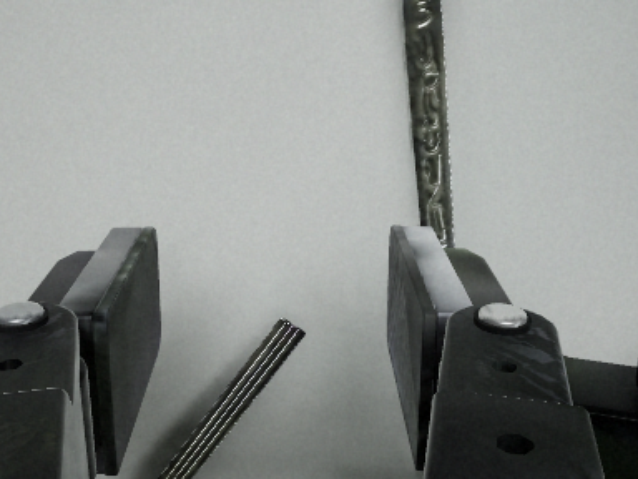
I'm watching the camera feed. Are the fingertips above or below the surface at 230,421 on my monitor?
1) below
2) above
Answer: 2)
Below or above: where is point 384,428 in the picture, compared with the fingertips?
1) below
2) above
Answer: 1)
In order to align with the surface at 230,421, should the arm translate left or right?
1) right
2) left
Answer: 2)
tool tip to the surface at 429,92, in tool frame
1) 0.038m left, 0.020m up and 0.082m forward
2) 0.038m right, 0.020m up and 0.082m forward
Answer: 2)
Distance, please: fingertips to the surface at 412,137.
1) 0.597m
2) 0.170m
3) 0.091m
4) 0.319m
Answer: 3)
